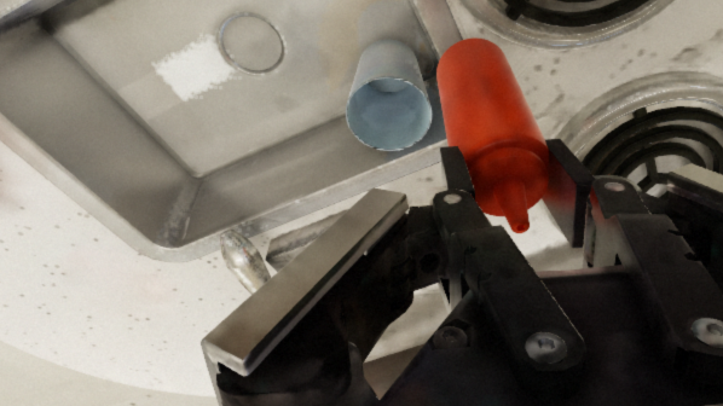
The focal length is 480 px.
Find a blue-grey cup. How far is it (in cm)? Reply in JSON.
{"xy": [404, 111], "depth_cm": 31.2}
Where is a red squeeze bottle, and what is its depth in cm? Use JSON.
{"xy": [467, 79], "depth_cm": 18.9}
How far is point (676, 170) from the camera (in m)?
0.12
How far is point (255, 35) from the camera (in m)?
0.31
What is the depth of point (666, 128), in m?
0.27
